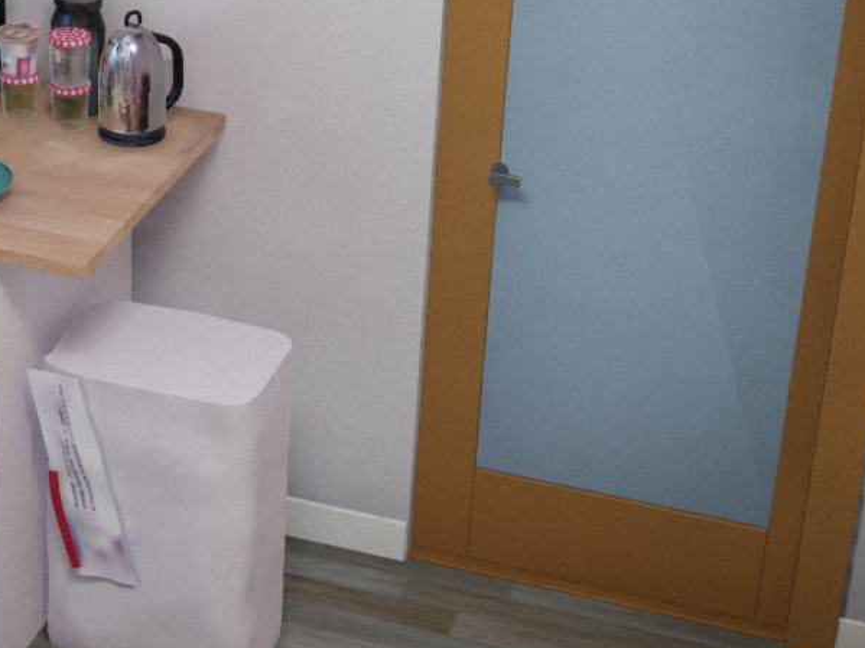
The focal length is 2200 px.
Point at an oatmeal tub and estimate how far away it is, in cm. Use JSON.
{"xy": [25, 48], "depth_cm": 403.2}
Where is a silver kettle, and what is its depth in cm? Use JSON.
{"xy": [130, 51], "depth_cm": 395.4}
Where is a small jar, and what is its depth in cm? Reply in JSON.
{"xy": [20, 101], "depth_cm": 407.7}
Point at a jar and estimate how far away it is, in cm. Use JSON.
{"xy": [68, 59], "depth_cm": 399.3}
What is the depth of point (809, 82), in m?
3.831
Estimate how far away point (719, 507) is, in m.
4.213
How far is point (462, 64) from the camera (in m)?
4.011
